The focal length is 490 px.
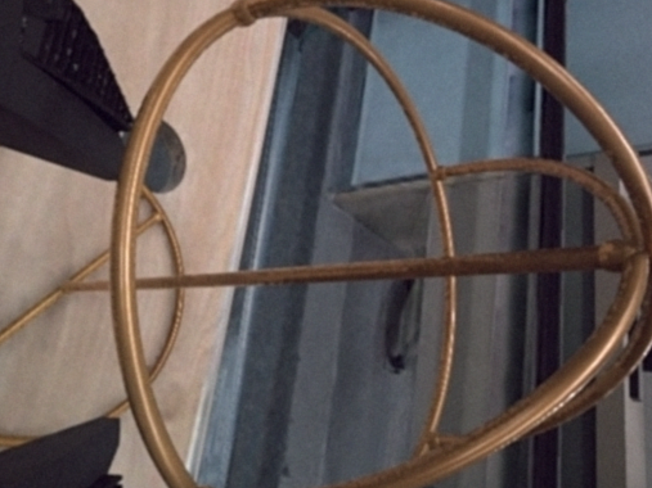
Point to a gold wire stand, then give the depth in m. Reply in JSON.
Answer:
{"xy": [641, 260], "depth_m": 0.105}

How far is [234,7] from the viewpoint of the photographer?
0.116m

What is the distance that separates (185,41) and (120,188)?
3.7 centimetres

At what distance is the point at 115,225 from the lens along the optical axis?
88 mm

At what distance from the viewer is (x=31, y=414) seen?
23.6 centimetres

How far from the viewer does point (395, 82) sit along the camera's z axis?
183 millimetres

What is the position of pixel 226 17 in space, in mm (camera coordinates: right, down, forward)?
(-23, -52, 115)

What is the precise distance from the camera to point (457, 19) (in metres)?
0.098

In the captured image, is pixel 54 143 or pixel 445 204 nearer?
pixel 54 143

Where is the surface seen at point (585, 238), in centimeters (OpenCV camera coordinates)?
(59.6, -1.2, 115.4)

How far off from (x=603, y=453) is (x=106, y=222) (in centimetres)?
107.3

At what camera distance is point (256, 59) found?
0.395 m

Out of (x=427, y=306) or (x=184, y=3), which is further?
(x=427, y=306)

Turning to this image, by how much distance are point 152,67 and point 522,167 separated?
0.786ft

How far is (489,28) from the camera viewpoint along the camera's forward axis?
97 mm

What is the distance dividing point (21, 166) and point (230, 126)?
0.156 m

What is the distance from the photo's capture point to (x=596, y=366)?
88 millimetres

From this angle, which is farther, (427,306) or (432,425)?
(427,306)
